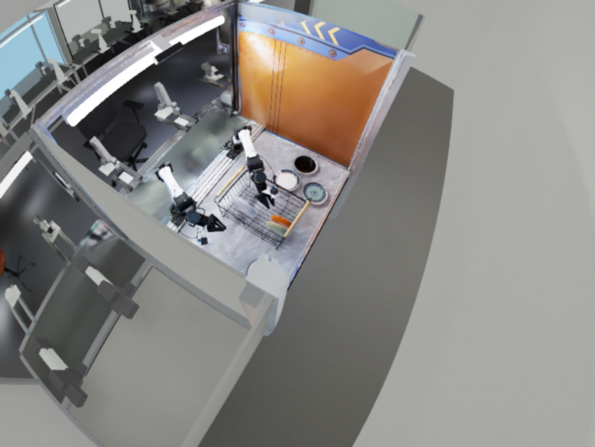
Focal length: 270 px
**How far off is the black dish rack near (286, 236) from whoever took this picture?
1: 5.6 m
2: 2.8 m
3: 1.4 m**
3

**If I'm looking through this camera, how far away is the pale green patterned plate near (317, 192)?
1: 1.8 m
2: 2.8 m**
1

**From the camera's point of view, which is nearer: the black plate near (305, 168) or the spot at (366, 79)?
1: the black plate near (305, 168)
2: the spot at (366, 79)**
2

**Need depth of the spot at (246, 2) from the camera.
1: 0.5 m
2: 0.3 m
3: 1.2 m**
3

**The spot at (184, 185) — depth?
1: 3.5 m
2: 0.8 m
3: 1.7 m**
3

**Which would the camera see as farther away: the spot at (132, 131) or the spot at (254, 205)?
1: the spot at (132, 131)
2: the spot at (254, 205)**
1

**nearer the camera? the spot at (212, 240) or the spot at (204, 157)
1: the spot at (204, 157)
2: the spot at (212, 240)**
2

